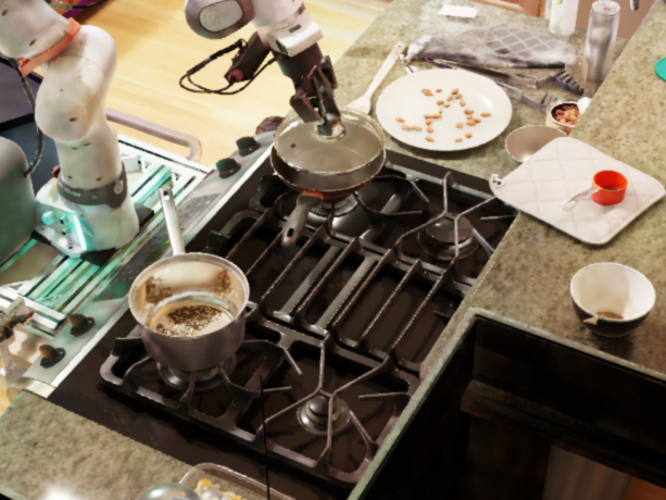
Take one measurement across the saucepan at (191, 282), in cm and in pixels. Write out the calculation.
Physical span ≈ 17.0 cm
Edge pixels: (144, 269), (247, 299)
Apparent span = √((247 − 144)² + (299 − 269)²) = 107 px
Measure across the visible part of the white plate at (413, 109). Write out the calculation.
Physical span ≈ 25.9 cm
Edge pixels: (375, 109), (511, 109)
Apparent span = 511 − 375 = 136 px
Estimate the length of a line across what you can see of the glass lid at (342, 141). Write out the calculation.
Physical span ≈ 19.0 cm
Edge pixels: (273, 141), (384, 141)
Apparent span = 384 − 273 = 111 px
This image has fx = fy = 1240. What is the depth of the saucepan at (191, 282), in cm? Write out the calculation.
Distance = focal length × physical span ÷ apparent span = 1240 × 17.0 ÷ 107 = 197.0 cm
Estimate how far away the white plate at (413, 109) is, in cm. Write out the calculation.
Distance = focal length × physical span ÷ apparent span = 1240 × 25.9 ÷ 136 = 236.1 cm
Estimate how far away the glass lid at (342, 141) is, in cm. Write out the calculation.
Distance = focal length × physical span ÷ apparent span = 1240 × 19.0 ÷ 111 = 212.3 cm
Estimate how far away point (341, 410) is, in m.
1.84
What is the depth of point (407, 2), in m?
2.72
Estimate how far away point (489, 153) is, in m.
2.31
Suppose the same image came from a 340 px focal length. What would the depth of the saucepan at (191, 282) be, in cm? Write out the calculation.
Distance = focal length × physical span ÷ apparent span = 340 × 17.0 ÷ 107 = 54.0 cm
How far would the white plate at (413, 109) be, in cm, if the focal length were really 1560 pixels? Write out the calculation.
Distance = focal length × physical span ÷ apparent span = 1560 × 25.9 ÷ 136 = 297.1 cm
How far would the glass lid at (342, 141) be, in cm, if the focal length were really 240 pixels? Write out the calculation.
Distance = focal length × physical span ÷ apparent span = 240 × 19.0 ÷ 111 = 41.1 cm
